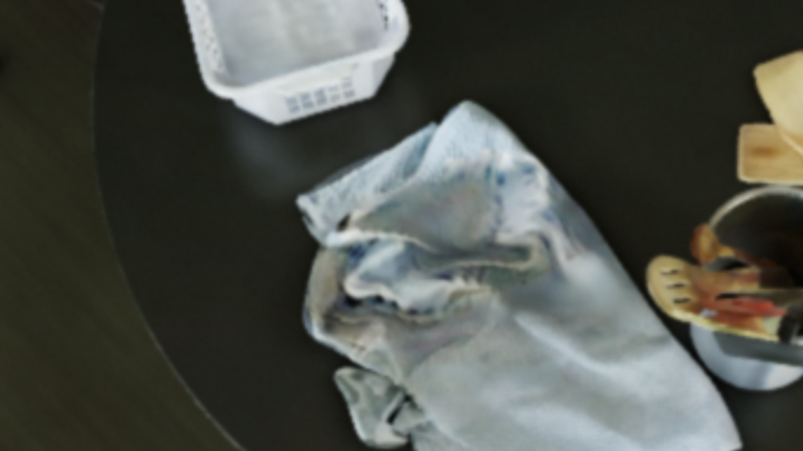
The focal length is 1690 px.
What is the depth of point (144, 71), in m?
1.67
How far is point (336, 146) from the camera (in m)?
1.65
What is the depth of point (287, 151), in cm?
164.5
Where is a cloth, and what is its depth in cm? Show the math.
Pixel: (449, 236)
Opposite edges: (356, 432), (615, 258)
Size in pixels = sqrt((615 - 356)**2 + (432 - 258)**2) = 312 px
Real size ~ 29.1 cm
Depth = focal length * real size / size in pixels = 1690 * 29.1 / 312 = 157.6 cm
